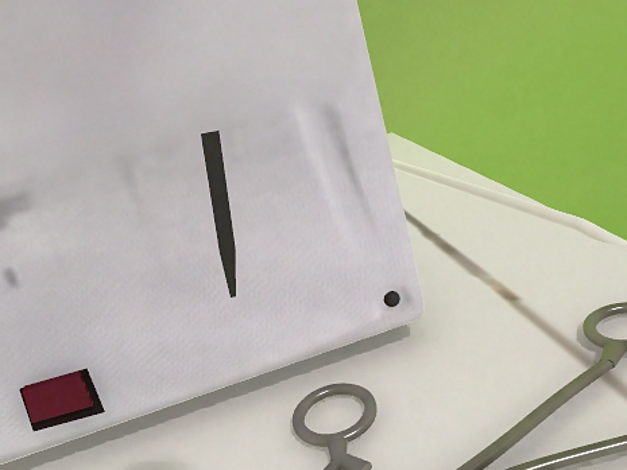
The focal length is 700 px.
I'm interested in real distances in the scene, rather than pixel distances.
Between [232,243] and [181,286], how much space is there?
22 mm

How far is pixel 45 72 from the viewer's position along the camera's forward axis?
0.20 m

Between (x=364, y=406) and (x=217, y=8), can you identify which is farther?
(x=364, y=406)

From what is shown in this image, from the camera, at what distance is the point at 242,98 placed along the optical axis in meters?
0.21

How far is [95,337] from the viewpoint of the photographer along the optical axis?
22.6 centimetres

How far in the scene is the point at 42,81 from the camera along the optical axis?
0.654 feet

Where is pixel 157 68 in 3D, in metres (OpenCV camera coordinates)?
(-0.047, -0.050, 0.206)

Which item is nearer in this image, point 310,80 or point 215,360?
point 310,80

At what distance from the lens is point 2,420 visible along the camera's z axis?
0.23 m

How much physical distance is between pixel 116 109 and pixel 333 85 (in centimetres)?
6.7

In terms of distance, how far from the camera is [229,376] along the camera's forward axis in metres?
0.24

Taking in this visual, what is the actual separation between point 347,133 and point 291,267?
0.05m

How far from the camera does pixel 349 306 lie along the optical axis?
0.802ft

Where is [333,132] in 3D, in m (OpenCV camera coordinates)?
(0.006, -0.033, 0.224)

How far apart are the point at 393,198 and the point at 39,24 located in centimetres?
12.2

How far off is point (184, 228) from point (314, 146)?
0.05m

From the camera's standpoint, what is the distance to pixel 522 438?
7.62 inches

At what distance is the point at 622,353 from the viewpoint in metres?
0.22

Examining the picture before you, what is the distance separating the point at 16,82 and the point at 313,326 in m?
0.12

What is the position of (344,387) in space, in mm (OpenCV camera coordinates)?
(10, 52, 238)

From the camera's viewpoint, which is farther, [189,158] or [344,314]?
[344,314]
